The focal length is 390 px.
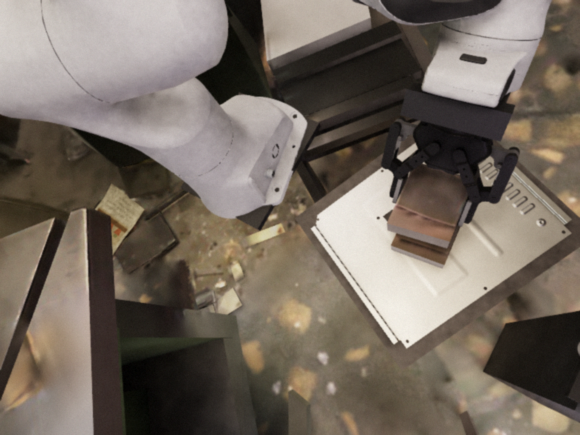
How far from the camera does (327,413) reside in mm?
1092

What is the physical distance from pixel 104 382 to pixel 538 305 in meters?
1.045

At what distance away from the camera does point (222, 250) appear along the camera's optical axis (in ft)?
4.356

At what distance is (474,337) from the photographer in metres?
1.045

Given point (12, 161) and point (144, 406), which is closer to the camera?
point (144, 406)

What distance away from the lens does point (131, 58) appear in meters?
0.313

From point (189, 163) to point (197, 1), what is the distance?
0.705 feet

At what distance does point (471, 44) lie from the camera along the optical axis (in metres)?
0.343

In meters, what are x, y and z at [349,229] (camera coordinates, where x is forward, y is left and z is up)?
(0.620, -0.094, -0.020)

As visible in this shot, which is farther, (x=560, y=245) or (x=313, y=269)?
(x=313, y=269)

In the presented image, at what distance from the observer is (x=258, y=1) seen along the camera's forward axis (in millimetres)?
1045

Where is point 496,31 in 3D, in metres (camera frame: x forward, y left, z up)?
(0.330, -0.174, 0.157)

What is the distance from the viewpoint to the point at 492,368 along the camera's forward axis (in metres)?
0.932

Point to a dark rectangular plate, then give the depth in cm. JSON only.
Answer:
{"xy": [152, 237], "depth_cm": 141.1}

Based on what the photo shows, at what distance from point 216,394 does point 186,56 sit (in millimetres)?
980

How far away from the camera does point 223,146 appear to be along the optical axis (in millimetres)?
503

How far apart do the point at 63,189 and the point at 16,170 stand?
0.304 meters
